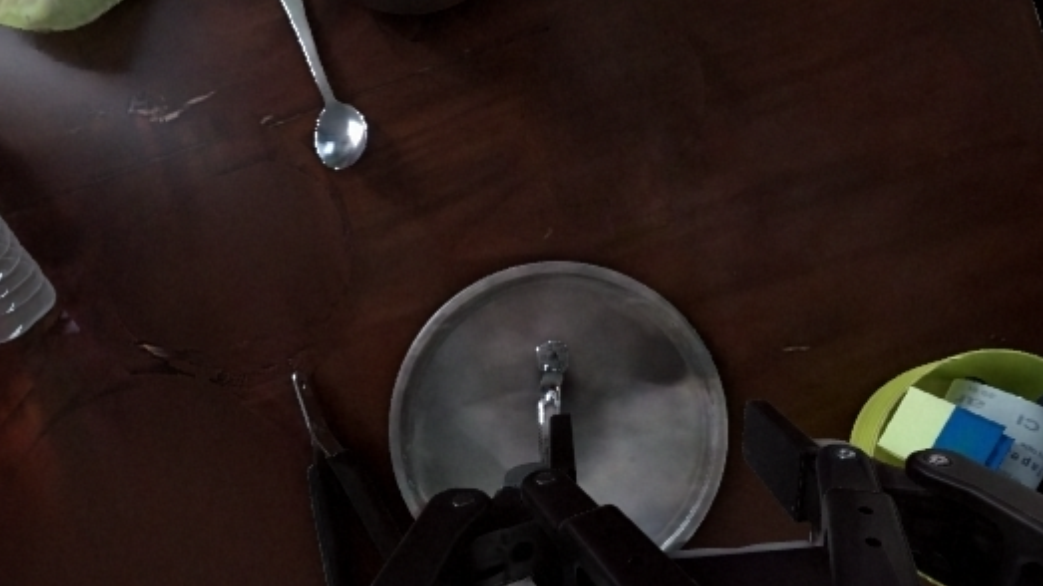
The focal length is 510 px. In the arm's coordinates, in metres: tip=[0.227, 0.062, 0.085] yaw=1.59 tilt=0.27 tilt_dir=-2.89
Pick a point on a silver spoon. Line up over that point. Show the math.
Silver spoon: pixel (346, 142)
Going straight down, the gripper lands at: (630, 389)
Offset right in the picture ≈ -0.152 m
Offset up in the picture ≈ 0.151 m
Picture right, in the arm's axes = (cos(yaw), sin(yaw)) = (cos(1.59), sin(1.59)) = (-0.019, 1.000)
Picture up, in the arm's axes = (-sin(yaw), cos(yaw)) = (-1.000, -0.019)
Move = offset right * picture right + offset up * picture up = -0.152 * (-0.019, 1.000) + 0.151 * (-1.000, -0.019) = (-0.148, -0.155) m
Goal = tip + move = (0.227, 0.062) + (-0.148, -0.155) = (0.079, -0.093) m
Length of the move = sqrt((-0.148)^2 + (-0.155)^2) = 0.214 m
Lined up to begin with (within 0.02 m)? 0.214 >= 0.02, so no
